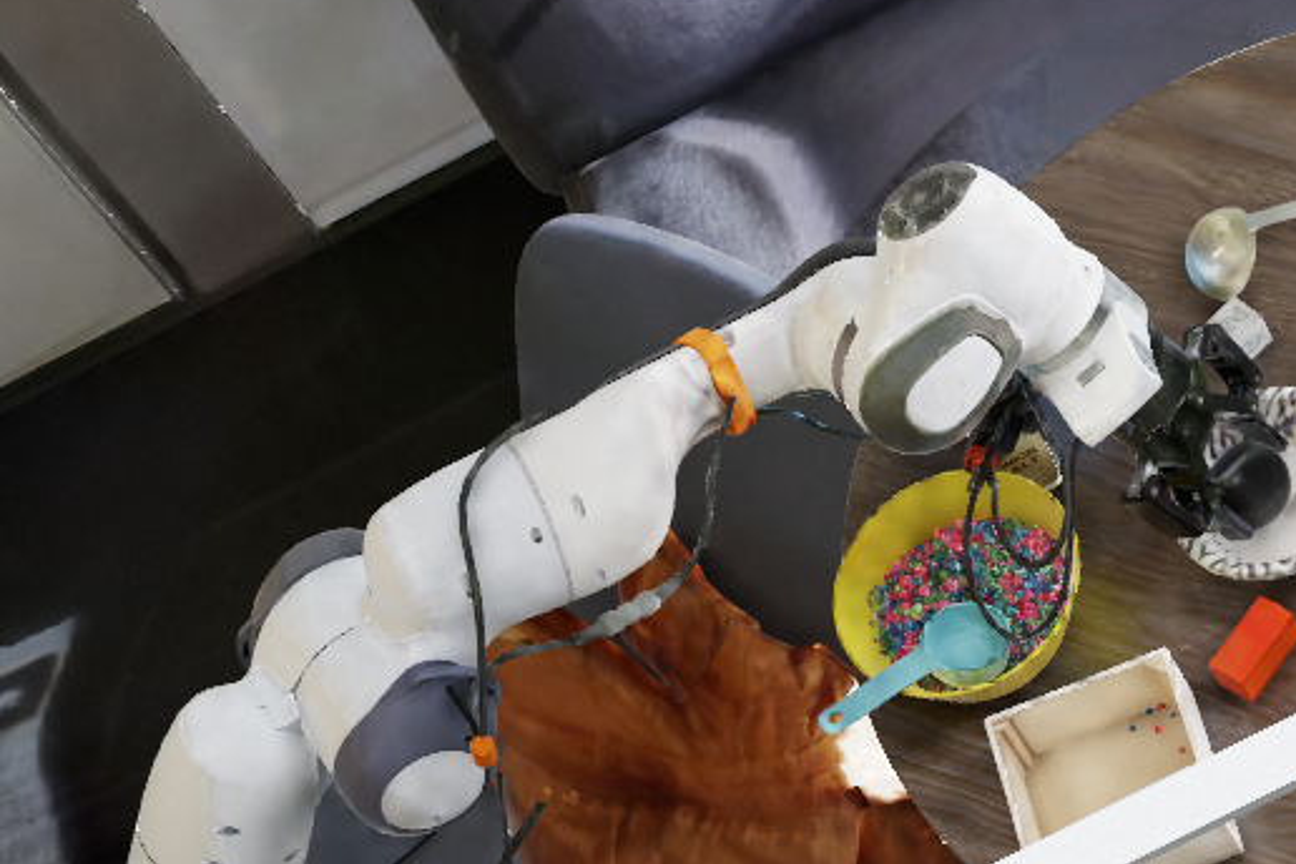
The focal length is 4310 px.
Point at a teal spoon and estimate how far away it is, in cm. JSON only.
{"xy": [968, 649], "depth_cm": 291.4}
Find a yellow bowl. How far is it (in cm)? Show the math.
Pixel: (953, 498)
Edges: (845, 652), (935, 474)
Span in the image = sqrt((935 - 845)**2 + (652 - 474)**2) = 199 px
Physical span ~ 14.3 cm
Distance from the camera = focal length * physical span / span in the image = 4310 * 14.3 / 199 = 309.7 cm
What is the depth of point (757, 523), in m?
3.622
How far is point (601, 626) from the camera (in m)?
2.760
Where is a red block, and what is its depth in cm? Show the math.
Pixel: (1242, 664)
Edges: (1227, 688), (1284, 610)
Span in the image = sqrt((1284 - 1227)**2 + (688 - 610)**2) = 97 px
Physical span ~ 6.4 cm
Distance from the camera = focal length * physical span / span in the image = 4310 * 6.4 / 97 = 284.4 cm
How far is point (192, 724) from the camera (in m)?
2.696
